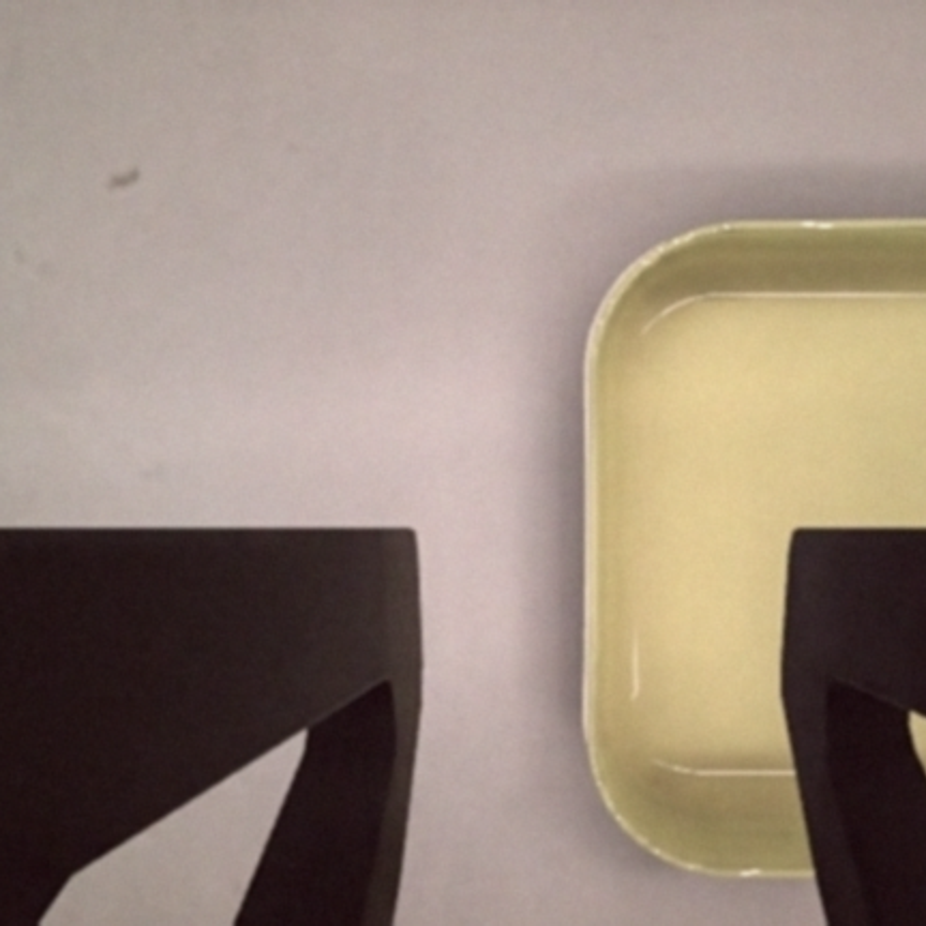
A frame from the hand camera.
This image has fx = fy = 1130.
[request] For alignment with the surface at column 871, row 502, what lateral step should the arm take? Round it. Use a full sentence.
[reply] Measured left/right from the fingertips, the surface at column 871, row 502 sits 4 cm to the right.
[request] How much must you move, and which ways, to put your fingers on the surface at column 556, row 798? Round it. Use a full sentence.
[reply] Seen from the gripper's frame, the fingertips reach the surface at column 556, row 798 by moving 0 cm to the left, 6 cm down and 6 cm forward.
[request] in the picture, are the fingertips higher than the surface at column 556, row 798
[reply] Yes.
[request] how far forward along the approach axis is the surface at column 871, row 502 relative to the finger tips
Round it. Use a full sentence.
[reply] The remaining forward travel before the fingers are even with the surface at column 871, row 502 is 7 cm.
